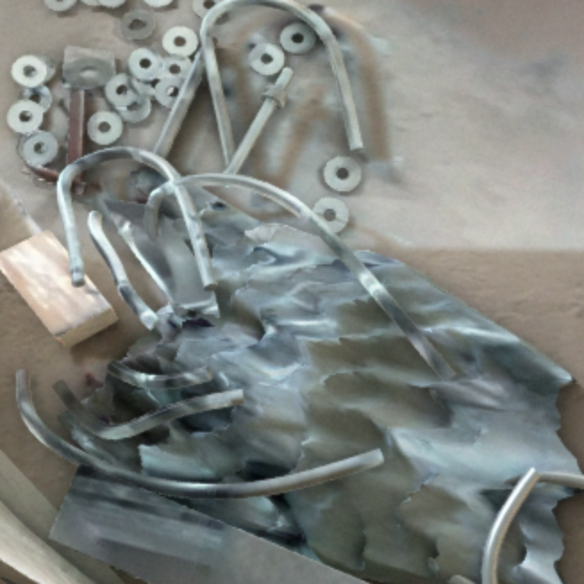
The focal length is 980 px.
Prompt: Tell me the distance from the camera to the point at (392, 43).
Options: 136.5 cm | 74.4 cm
Response: 74.4 cm

Prompt: what depth is the point at (540, 259) at
Options: 70.9 cm | 154.1 cm
Response: 70.9 cm

Prompt: Distance of the point at (395, 397) from the lens?
Options: 128.1 cm | 33.7 cm | 65.7 cm
Response: 65.7 cm

Prompt: At what distance from the camera does the point at (479, 174) appear?
Options: 72.2 cm | 136.3 cm | 38.2 cm
Response: 72.2 cm

Prompt: Is it more than 30 cm from the camera to the point at (317, 193)?
Options: No | Yes
Response: Yes

Prompt: What's the camera depth reading for the point at (108, 315)?
Options: 142.6 cm | 30.1 cm | 65.6 cm | 13.9 cm
Response: 65.6 cm

